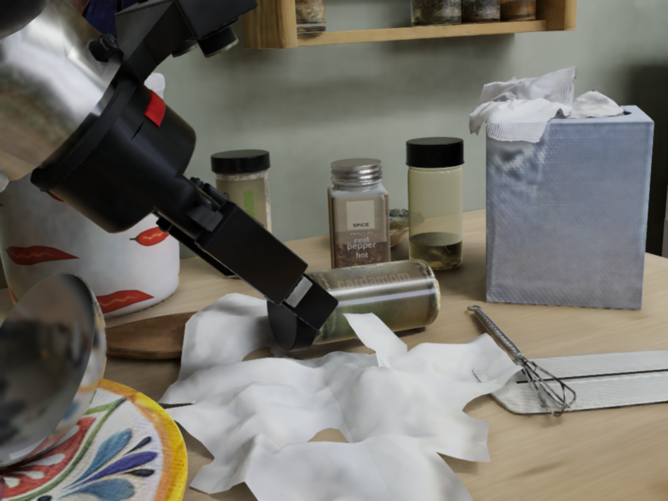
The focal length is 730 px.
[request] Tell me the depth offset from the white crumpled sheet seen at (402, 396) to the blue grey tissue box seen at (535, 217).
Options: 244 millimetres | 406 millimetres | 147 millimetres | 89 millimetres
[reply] 147 millimetres
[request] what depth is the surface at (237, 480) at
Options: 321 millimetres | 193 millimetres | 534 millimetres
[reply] 321 millimetres
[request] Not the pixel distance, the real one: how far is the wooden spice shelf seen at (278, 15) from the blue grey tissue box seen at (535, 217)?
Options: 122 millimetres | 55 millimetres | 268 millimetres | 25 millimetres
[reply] 268 millimetres
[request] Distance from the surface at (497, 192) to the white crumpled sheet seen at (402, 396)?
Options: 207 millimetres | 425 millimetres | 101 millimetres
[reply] 207 millimetres
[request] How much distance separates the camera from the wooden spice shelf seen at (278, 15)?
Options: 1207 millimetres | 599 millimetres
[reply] 599 millimetres
